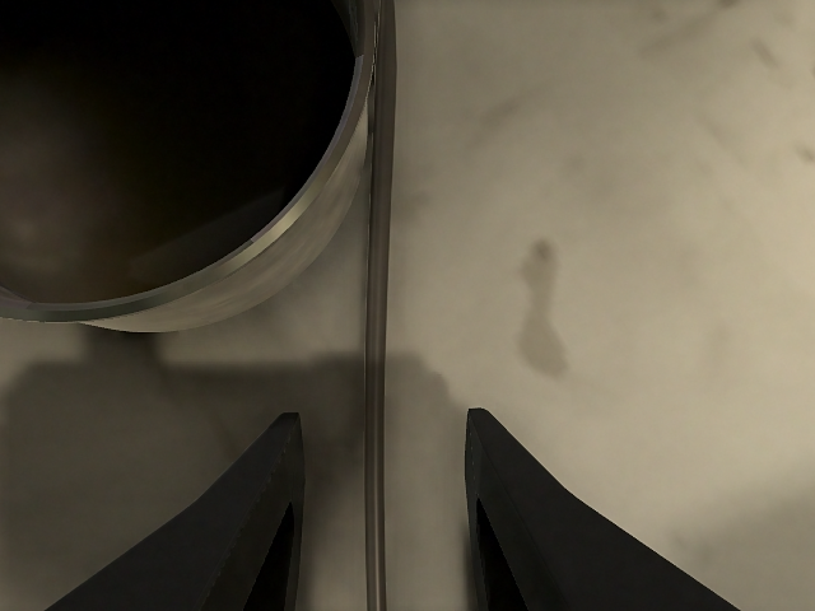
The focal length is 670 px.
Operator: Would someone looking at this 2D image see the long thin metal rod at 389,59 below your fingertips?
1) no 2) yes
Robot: 1
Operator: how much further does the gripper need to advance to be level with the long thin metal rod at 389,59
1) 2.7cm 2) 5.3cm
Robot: 2
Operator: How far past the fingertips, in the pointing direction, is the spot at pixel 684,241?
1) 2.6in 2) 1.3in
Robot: 2
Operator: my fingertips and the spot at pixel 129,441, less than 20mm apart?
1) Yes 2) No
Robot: 2
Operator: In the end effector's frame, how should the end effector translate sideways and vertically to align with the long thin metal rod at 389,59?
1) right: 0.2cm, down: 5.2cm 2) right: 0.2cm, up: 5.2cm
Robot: 2
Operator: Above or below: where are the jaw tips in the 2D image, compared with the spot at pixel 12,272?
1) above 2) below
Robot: 2
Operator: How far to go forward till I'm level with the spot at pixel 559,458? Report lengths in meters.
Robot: 0.006m
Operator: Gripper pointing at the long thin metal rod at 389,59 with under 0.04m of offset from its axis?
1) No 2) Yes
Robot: 1
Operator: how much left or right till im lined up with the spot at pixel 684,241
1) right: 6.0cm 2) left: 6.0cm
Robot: 1
